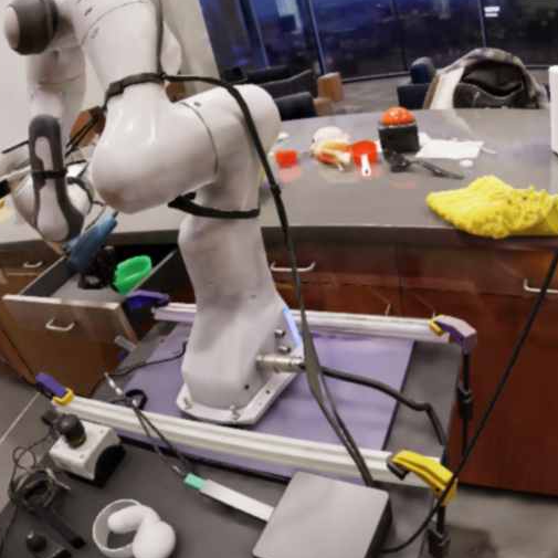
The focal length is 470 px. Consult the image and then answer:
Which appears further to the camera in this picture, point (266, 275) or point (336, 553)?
point (266, 275)

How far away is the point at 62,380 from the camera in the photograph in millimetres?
2020

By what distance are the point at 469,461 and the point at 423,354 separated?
2.225ft

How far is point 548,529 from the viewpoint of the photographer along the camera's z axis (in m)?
1.061

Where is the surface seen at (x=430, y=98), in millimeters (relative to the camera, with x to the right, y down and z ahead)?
(605, -748, 1765)

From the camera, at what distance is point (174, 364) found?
766 millimetres

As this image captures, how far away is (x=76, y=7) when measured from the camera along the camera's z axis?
1.646 ft

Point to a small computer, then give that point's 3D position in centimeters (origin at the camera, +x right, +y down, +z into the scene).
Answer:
(330, 523), at (5.0, 24.0, 41.9)

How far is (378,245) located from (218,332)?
0.427m

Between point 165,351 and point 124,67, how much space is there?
1.590ft

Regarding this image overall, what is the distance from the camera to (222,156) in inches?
21.19

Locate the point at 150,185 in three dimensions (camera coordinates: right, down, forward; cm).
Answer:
(-13.9, -10.4, 49.4)

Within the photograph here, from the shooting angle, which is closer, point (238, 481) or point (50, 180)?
point (238, 481)

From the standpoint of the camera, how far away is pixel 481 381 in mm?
982

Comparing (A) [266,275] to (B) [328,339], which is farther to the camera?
(B) [328,339]

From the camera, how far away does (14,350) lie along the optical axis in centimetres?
208.2

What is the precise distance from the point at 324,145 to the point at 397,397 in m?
0.856

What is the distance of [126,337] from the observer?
0.980m
